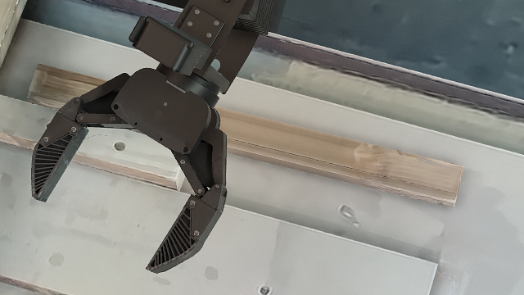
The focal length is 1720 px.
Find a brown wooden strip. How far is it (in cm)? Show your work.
Location: (296, 155)
Endpoints: (329, 177), (339, 136)
Size in pixels = sqrt((339 - 329)^2 + (177 - 136)^2) = 42 px
True size: about 4.0 cm
Distance = focal length * true size / size in pixels = 1720 * 4.0 / 42 = 163.8 cm
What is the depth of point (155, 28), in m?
1.28
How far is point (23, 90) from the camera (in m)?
1.67
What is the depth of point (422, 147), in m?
1.64
